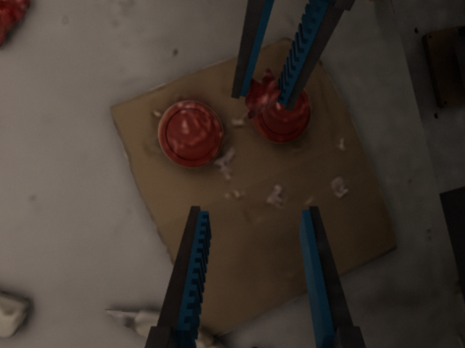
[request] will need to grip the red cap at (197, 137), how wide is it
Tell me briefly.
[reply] The red cap at (197, 137) is approximately 4 centimeters in width.
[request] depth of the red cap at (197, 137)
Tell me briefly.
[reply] The red cap at (197, 137) has a depth from the camera of 19 centimeters.
